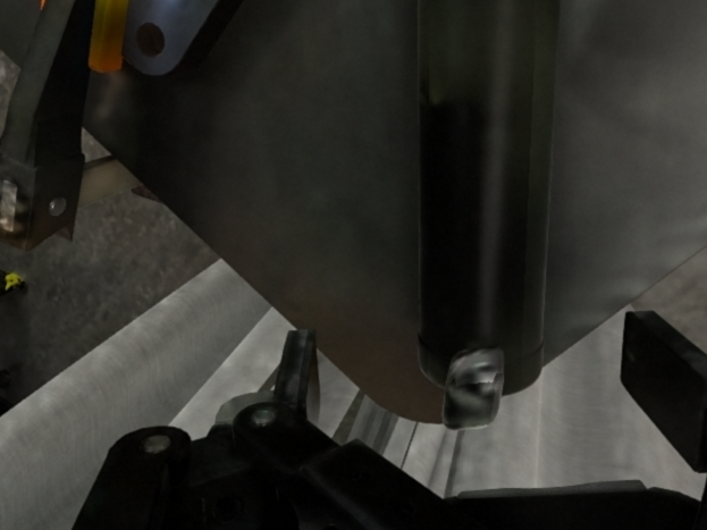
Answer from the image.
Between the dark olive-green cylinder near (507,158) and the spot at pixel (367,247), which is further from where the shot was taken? The spot at pixel (367,247).
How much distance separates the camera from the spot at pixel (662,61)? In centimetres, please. 17.5 centimetres.
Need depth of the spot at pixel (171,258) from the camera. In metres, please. 1.427 metres.
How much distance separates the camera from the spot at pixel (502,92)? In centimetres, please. 15.5 centimetres.
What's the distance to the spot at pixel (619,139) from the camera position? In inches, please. 7.3 inches.
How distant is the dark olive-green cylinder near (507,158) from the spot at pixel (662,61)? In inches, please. 2.4 inches.
